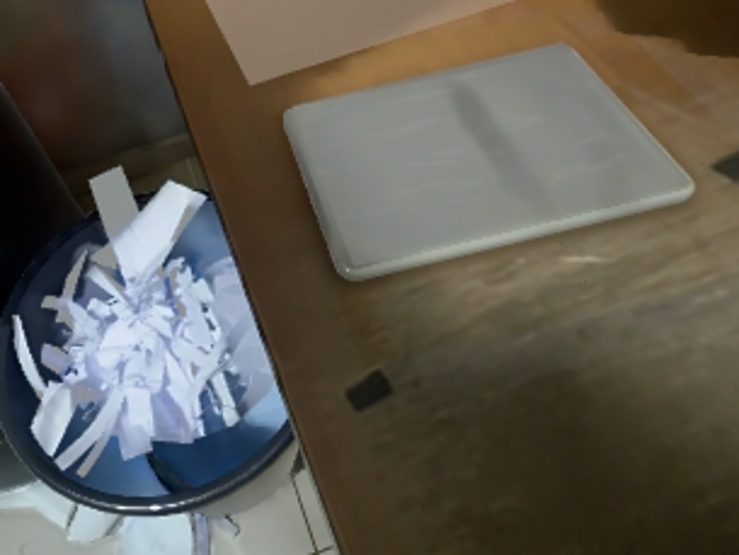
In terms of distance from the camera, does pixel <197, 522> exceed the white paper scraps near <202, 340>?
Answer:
yes
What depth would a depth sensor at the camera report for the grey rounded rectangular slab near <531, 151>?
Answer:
around 264 mm
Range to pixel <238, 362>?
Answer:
around 600 mm
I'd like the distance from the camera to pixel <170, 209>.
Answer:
around 588 mm
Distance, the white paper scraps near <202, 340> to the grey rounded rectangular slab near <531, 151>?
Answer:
around 455 mm
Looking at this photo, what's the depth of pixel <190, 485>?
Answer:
around 923 mm
